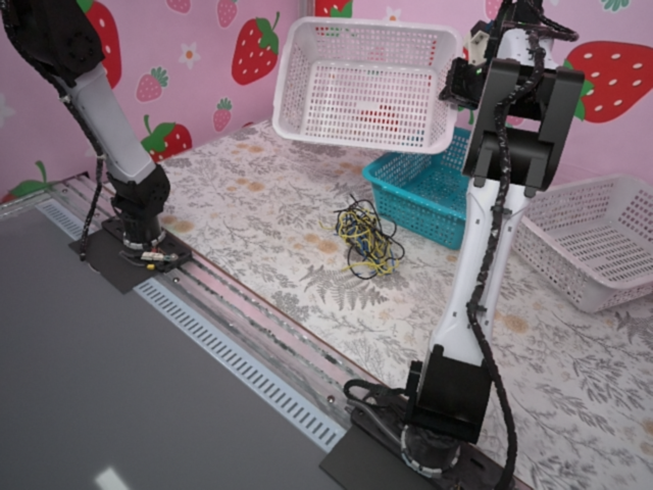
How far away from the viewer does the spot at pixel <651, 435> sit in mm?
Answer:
600
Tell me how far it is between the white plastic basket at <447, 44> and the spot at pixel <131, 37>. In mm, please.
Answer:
669
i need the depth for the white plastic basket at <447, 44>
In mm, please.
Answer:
893
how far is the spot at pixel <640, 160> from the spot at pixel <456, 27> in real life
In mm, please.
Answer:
513
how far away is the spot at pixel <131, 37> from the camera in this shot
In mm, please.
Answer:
968
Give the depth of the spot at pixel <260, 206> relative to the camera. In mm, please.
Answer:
964
